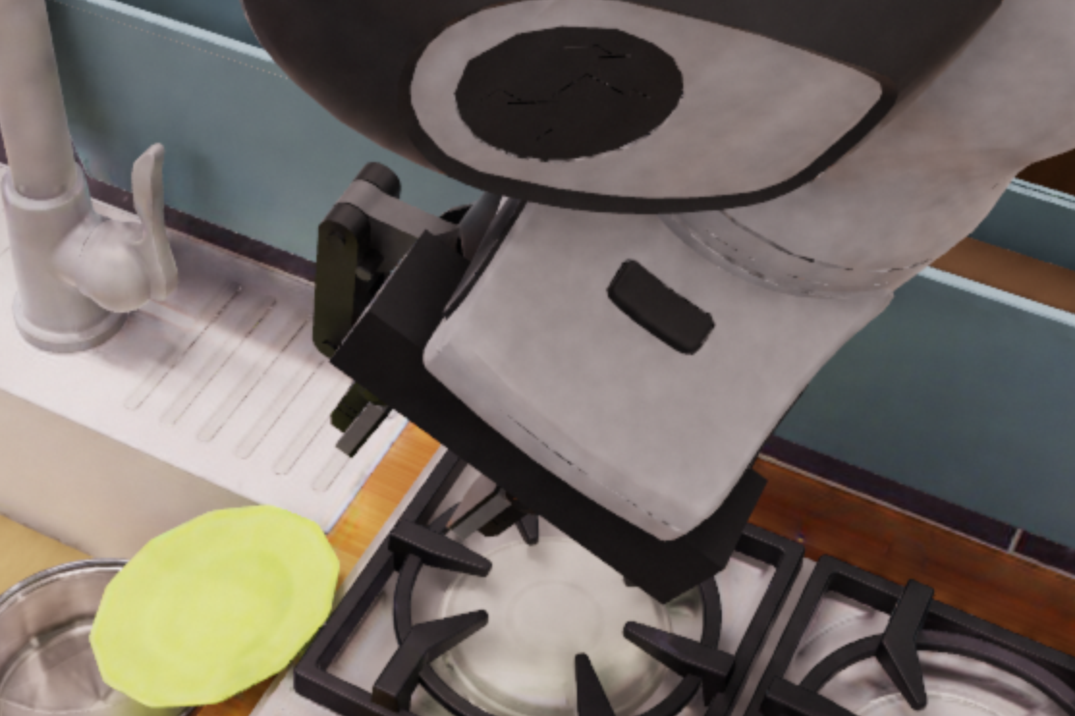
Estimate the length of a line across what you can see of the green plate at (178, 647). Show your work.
Real span ≈ 9.5 cm
Edges: (98, 664), (331, 548)
Span in pixels = sqrt((331 - 98)^2 + (664 - 548)^2) = 260 px
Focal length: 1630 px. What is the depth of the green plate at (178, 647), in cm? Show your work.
Depth = focal length * real span / span in pixels = 1630 * 9.5 / 260 = 59.6 cm
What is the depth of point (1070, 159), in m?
0.645
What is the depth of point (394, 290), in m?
0.331
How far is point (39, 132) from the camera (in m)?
0.620
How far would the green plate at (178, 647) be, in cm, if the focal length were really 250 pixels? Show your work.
Depth = focal length * real span / span in pixels = 250 * 9.5 / 260 = 9.1 cm
